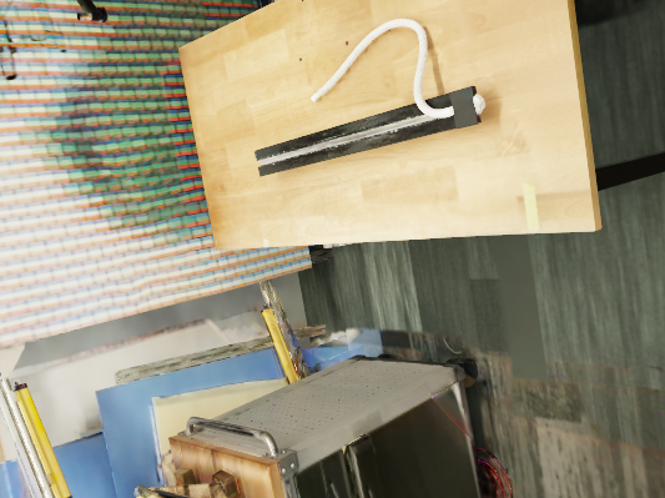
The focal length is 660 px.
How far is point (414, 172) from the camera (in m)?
1.40
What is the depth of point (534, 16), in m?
1.14
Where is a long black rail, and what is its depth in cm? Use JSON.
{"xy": [464, 111], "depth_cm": 121.5}
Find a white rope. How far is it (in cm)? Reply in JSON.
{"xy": [369, 40], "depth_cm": 139.7}
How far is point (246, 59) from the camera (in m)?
1.72
